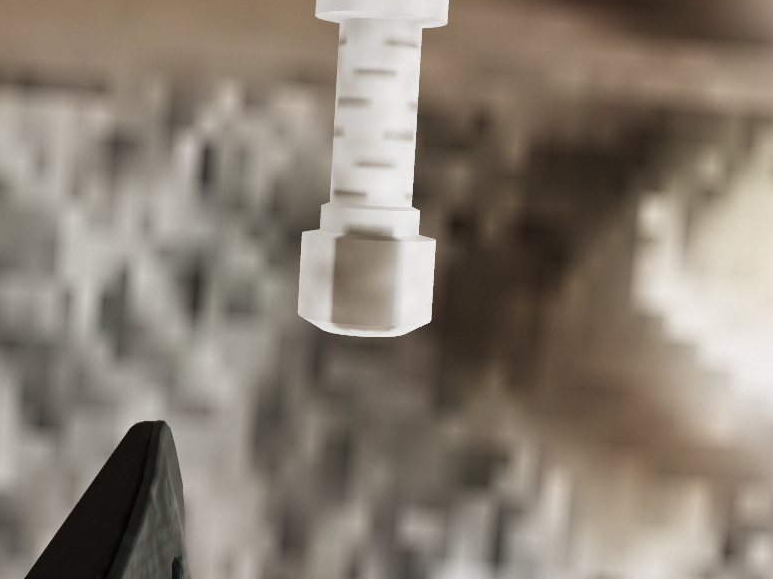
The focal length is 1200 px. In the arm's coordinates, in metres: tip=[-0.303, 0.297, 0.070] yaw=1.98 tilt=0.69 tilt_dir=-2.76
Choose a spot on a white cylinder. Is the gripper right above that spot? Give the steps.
White cylinder: at (370, 235)
Going straight down, the gripper lands at: (447, 360)
Gap right in the image ≈ -0.011 m
Gap up in the image ≈ 0.020 m
Image right, in the arm's axes = (cos(yaw), sin(yaw)) = (cos(1.98), sin(1.98)) = (-0.398, 0.917)
Image up, in the arm's axes = (-sin(yaw), cos(yaw)) = (-0.917, -0.398)
Move = gap right * image right + gap up * image up = -0.011 * (-0.398, 0.917) + 0.020 * (-0.917, -0.398) = (-0.014, -0.018) m
Goal = tip + move = (-0.303, 0.297) + (-0.014, -0.018) = (-0.317, 0.279) m
Distance to move = sqrt((-0.014)^2 + (-0.018)^2) = 0.023 m
Lined up (within 0.02 m)? 0.023 >= 0.02, so no
